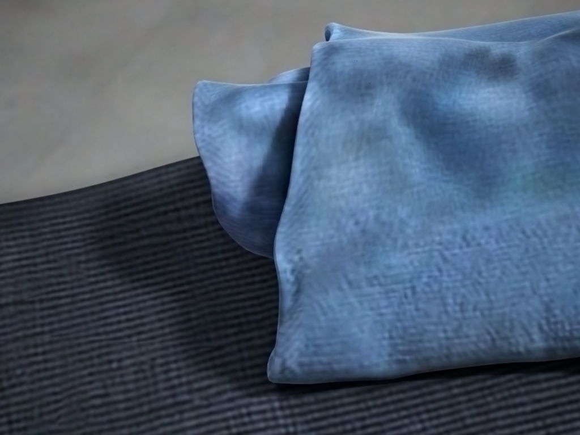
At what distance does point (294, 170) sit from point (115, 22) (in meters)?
0.186

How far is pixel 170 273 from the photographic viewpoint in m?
0.380

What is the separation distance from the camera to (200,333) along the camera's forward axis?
1.190ft

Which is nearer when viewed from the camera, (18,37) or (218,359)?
(218,359)

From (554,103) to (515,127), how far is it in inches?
0.46

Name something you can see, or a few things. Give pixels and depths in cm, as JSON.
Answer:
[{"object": "blue cloth", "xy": [465, 160], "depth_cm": 33.4}]

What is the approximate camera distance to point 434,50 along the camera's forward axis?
13.01 inches

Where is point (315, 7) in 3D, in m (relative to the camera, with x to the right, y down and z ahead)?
(0.009, -0.077, 0.479)

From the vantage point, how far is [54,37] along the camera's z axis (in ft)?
1.570

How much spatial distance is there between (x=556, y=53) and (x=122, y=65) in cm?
18.0

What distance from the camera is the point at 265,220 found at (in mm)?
344

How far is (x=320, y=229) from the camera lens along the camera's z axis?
1.046ft

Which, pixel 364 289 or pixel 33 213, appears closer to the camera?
pixel 364 289

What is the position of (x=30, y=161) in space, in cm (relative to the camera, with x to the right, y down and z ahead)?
(-8.5, -1.8, 42.8)

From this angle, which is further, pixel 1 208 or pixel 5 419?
pixel 1 208

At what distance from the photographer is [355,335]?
0.332 meters

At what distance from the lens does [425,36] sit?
36.4cm

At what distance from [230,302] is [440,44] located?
95mm
